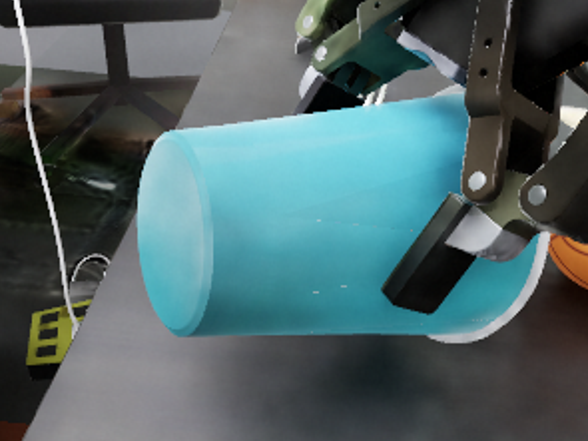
- How far is the point at column 307, row 184 from where the picture was taken? Round it.
- 20 cm, roughly.
- Which is the more faraway one, the point at column 68, row 202 or the point at column 36, row 426?
- The point at column 68, row 202 is the more distant one.
- Estimate, in the real 3D scene, the distance from the point at column 288, row 276 to the point at column 307, row 184. Round it.
- About 3 cm, straight-line.
- What's the spatial distance between the point at column 327, row 72 and the point at column 36, row 426? Round it.
- Close to 16 cm.
- What's the distance to the point at column 288, row 276 from the camera position? Round it.
- Maybe 19 cm.
- What is the distance between the camera and the point at column 515, row 346? Round it.
- Looks like 29 cm.
